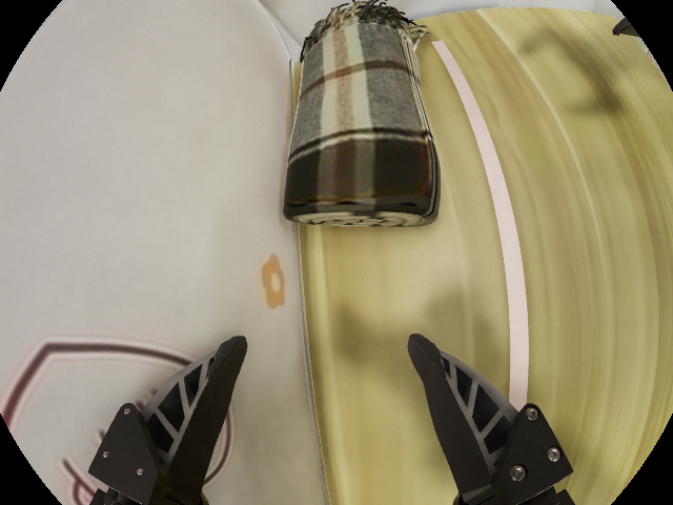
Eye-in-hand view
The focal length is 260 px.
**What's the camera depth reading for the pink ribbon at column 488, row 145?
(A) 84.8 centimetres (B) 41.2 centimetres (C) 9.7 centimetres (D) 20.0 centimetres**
D

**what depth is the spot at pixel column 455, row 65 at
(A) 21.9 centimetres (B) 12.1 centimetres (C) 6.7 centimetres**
A

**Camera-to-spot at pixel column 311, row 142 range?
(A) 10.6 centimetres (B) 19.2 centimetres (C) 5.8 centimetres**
B

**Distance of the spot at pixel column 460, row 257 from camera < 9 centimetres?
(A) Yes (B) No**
B

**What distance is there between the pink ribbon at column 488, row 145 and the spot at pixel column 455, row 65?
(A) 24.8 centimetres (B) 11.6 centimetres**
B

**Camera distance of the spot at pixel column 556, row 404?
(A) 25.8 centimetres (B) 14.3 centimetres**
B

